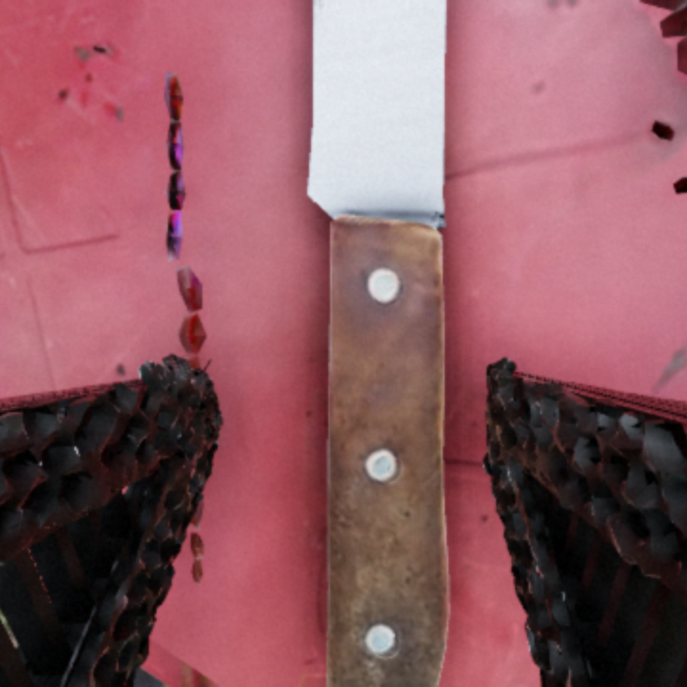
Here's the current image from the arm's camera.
Query: lateral offset of the point at column 241, row 527 from the gripper fingers? Round it.
Result: left: 1 inch
